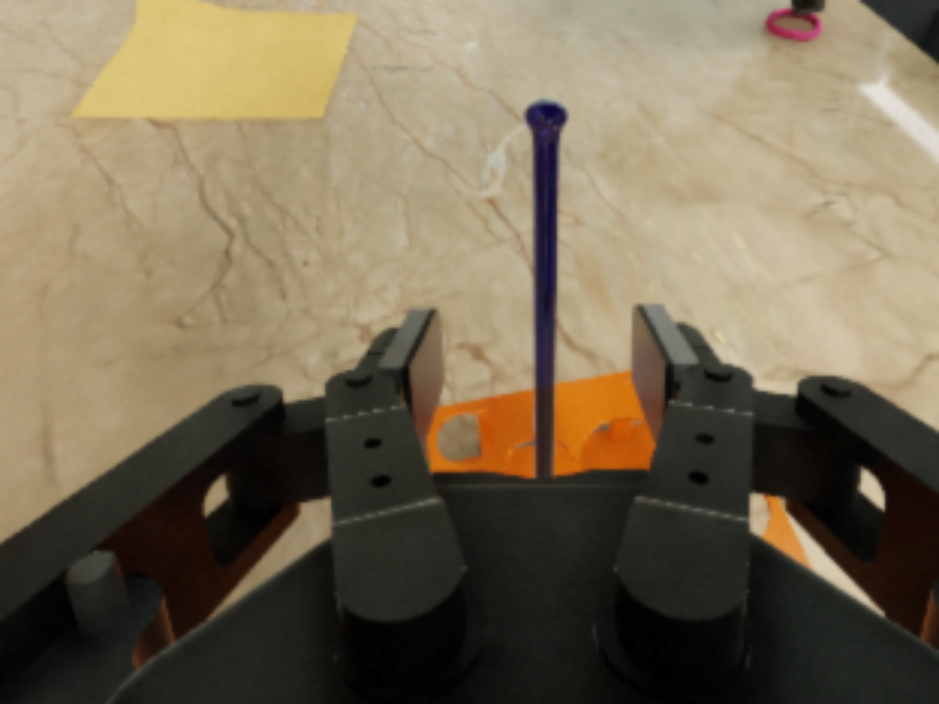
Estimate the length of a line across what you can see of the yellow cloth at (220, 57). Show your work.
Real span ≈ 17.1 cm
Endpoints: (114, 55), (342, 60)
Span in the image = √((342 - 114)² + (60 - 55)²) = 228 px
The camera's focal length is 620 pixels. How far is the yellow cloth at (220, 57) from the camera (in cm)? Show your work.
Depth = focal length · real span / span in the image = 620 · 17.1 / 228 = 46.5 cm
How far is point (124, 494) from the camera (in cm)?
8.3
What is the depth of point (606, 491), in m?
0.082
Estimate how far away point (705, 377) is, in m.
0.111
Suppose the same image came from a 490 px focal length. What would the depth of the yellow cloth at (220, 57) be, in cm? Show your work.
Depth = focal length · real span / span in the image = 490 · 17.1 / 228 = 36.8 cm
